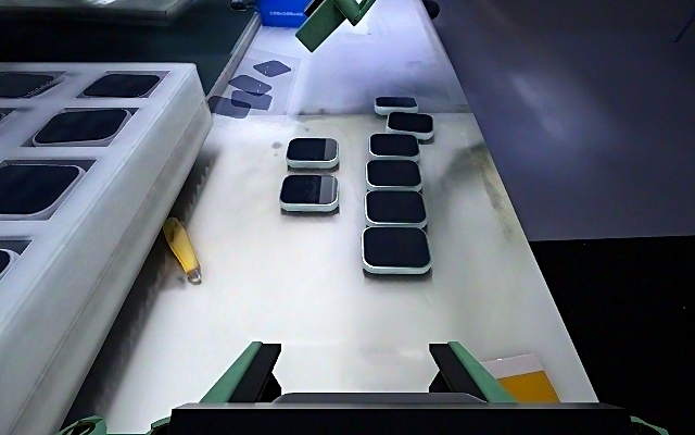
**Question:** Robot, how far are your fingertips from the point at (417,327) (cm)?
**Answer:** About 7.4 centimetres.

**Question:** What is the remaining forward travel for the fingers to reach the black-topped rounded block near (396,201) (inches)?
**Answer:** About 4.7 inches, forward only.

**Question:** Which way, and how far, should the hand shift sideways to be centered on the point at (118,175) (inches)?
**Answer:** Looks like 4.9 inches to the left.

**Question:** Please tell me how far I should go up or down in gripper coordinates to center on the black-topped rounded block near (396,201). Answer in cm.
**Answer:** The up/down move of the end effector in its own frame that lines it up with the black-topped rounded block near (396,201) is 6.7 centimetres up.

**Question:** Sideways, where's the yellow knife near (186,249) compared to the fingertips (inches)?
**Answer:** For the yellow knife near (186,249): 4.7 inches to the left.

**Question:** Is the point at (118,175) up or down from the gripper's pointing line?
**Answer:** For pointing at the point at (118,175), the required vertical shift in the gripper's own frame is up.

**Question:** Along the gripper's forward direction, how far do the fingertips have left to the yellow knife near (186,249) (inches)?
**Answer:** I'd say 3.7 inches.

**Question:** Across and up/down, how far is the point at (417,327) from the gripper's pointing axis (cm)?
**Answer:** The in-plane displacement from the gripper axis to the point at (417,327) amounts to 4.0 centimetres to the right and 1.1 centimetres down.

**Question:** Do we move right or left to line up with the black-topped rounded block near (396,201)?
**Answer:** The answer is right.

